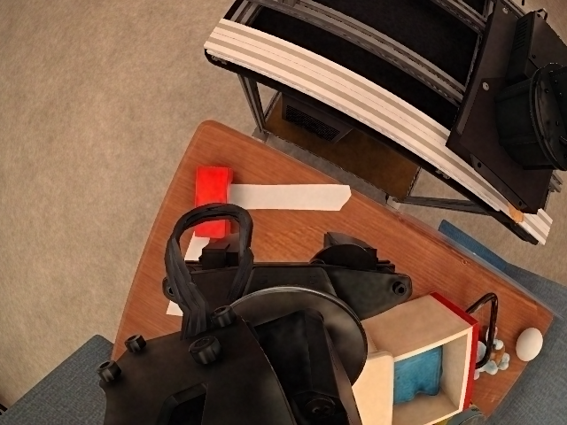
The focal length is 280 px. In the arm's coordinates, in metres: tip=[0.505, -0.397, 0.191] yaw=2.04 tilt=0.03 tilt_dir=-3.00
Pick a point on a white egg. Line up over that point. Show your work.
White egg: pixel (532, 338)
Going straight down, the gripper lands at: (284, 228)
Gap right in the image ≈ 0.340 m
Gap up in the image ≈ -0.157 m
Image right, in the arm's axes = (cos(yaw), sin(yaw)) = (cos(2.04), sin(2.04)) = (-0.452, 0.892)
Image up, in the arm's axes = (-sin(yaw), cos(yaw)) = (-0.892, -0.452)
Move = gap right × image right + gap up × image up = 0.340 × (-0.452, 0.892) + (-0.157) × (-0.892, -0.452) = (-0.014, 0.374) m
Goal = tip + move = (0.505, -0.397) + (-0.014, 0.374) = (0.491, -0.023) m
Distance to move = √((-0.014)² + 0.374²) = 0.374 m
Lined up before the move (within 0.02 m)? 0.374 ≥ 0.02, so no
